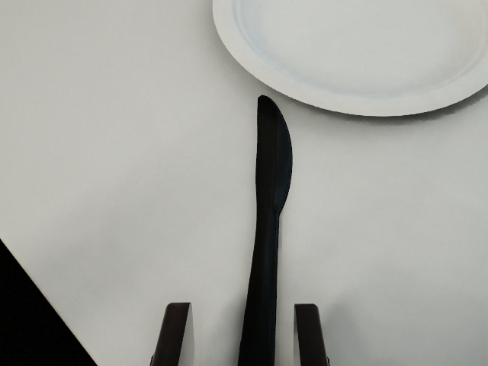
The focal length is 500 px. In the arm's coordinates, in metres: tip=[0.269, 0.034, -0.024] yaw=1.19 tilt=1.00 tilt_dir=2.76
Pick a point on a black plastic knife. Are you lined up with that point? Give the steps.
Black plastic knife: pixel (277, 143)
Where the gripper would land if it went straight down: (238, 349)
Offset right in the picture ≈ 0.017 m
Offset up in the picture ≈ 0.089 m
Picture right, in the arm's axes = (cos(yaw), sin(yaw)) = (cos(1.19), sin(1.19)) = (0.372, 0.928)
Picture up, in the arm's axes = (-sin(yaw), cos(yaw)) = (-0.928, 0.372)
Move = offset right × picture right + offset up × picture up = 0.017 × (0.372, 0.928) + 0.089 × (-0.928, 0.372) = (-0.076, 0.049) m
Target = tip + move = (0.269, 0.034) + (-0.076, 0.049) = (0.193, 0.083) m
Distance to move = √((-0.076)² + 0.049²) = 0.090 m
Lined up (within 0.02 m)? 0.090 ≥ 0.02, so no
